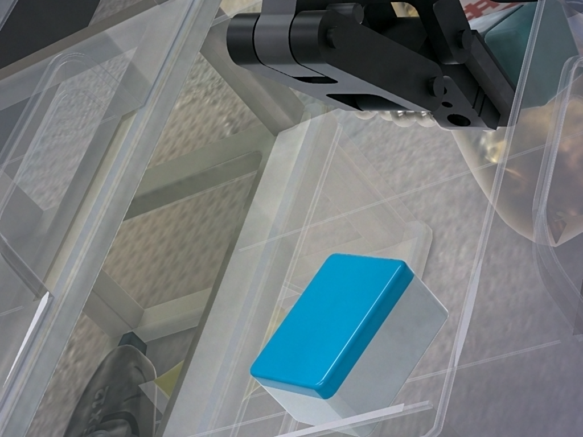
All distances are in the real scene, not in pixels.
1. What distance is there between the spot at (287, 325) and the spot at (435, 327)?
roughly 0.038 metres
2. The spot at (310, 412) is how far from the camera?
roughly 0.412 metres
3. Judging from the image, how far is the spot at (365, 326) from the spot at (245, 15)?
roughly 0.087 metres
